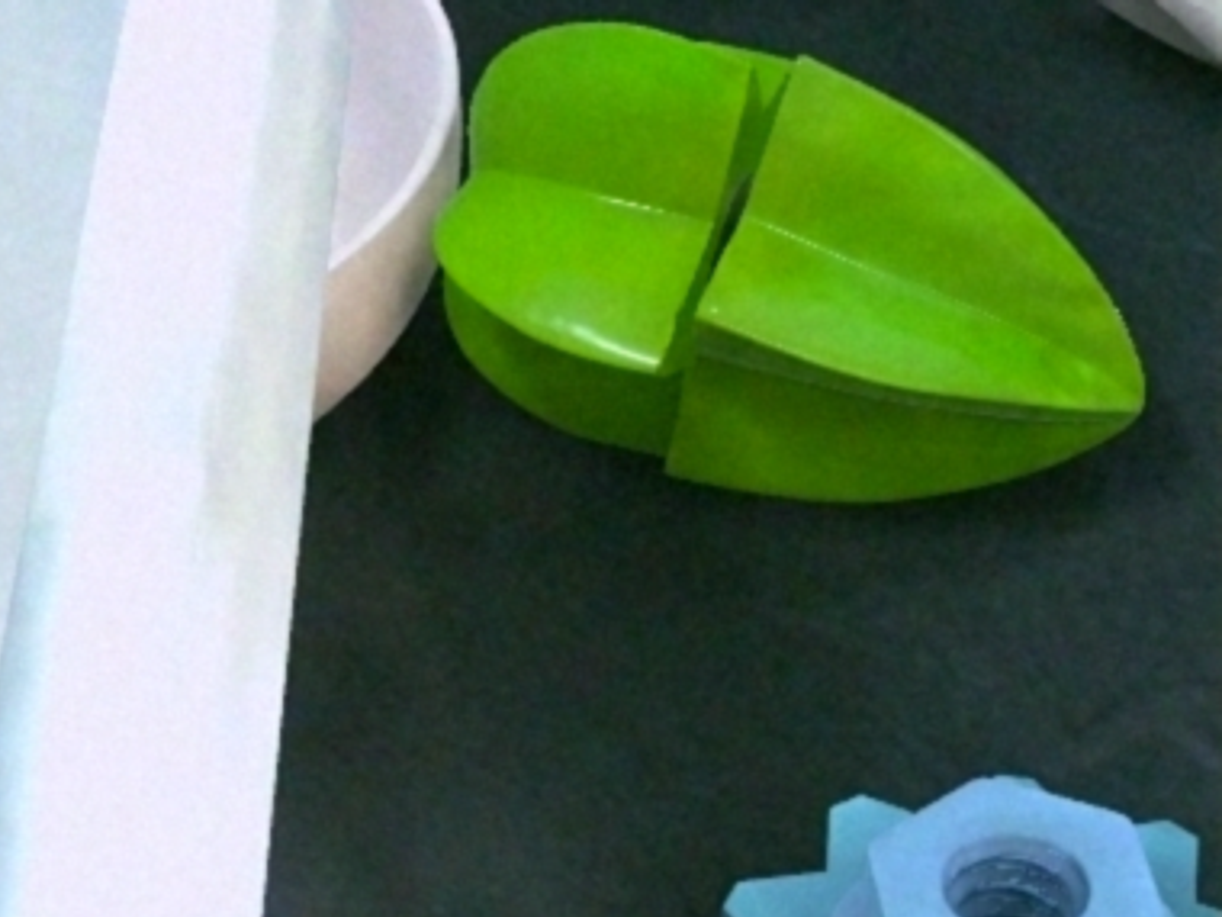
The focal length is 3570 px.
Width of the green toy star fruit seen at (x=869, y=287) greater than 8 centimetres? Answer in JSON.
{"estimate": false}

